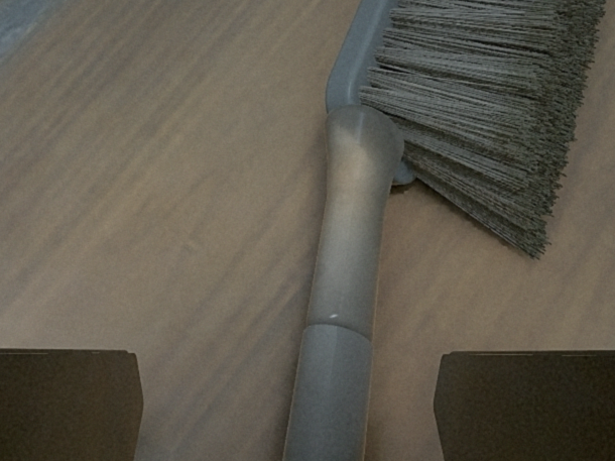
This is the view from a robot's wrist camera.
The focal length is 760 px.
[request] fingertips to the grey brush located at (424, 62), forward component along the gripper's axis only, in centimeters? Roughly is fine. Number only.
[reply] 8
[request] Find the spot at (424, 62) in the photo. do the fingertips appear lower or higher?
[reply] lower
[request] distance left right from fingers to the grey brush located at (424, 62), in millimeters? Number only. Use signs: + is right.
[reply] 31
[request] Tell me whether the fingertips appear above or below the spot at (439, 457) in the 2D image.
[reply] above
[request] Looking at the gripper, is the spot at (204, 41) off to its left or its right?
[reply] left
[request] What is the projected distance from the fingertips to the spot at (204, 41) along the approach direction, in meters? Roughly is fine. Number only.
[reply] 0.13
